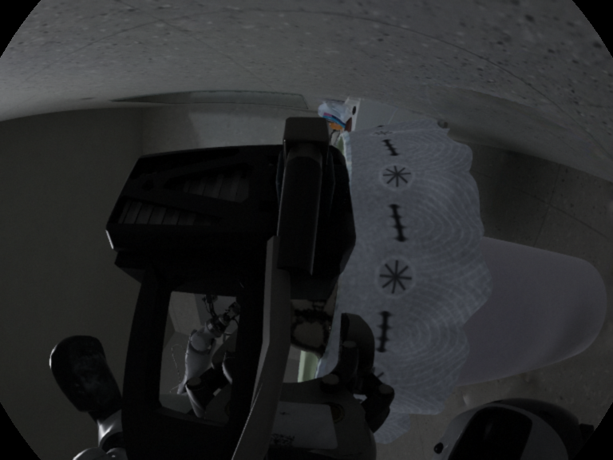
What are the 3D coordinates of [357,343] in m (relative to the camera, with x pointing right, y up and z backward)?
(0.031, -0.069, -0.133)

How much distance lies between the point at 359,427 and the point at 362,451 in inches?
0.49

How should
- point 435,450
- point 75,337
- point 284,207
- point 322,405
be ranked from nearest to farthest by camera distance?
point 284,207 < point 322,405 < point 75,337 < point 435,450

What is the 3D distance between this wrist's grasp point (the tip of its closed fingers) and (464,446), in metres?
0.911

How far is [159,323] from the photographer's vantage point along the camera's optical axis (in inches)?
1.76

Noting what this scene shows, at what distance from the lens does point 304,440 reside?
0.067 m

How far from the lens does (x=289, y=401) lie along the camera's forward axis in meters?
0.089

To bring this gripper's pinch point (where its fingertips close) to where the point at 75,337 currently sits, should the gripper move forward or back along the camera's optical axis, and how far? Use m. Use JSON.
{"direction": "forward", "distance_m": 0.196}

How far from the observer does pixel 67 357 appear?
1.080 ft

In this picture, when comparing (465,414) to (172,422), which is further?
(465,414)

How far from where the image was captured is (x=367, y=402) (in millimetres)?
93

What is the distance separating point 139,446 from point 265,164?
7.4 centimetres

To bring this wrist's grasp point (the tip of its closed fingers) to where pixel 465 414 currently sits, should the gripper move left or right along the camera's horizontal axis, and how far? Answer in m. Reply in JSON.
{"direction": "right", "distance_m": 0.572}

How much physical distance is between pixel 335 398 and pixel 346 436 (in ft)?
0.076

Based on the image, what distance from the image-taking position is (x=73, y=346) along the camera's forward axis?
0.355 metres

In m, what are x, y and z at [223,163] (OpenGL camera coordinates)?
(-0.022, 0.017, -0.059)

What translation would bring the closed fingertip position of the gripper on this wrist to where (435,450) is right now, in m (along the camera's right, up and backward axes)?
(0.473, -0.711, -0.338)

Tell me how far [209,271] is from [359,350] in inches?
4.60

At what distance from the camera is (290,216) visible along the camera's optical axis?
1.06 inches

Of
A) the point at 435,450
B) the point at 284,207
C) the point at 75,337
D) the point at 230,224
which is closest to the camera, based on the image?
the point at 284,207

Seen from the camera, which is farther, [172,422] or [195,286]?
[195,286]

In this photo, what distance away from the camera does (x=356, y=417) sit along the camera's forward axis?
3.10 inches

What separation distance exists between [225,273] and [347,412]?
3.26 inches

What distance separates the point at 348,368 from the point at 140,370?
0.096 metres

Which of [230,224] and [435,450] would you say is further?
[435,450]

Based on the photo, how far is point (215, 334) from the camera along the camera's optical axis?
2.675 feet

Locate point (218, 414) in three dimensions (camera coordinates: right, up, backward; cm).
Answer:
(-3.7, -7.8, -7.7)
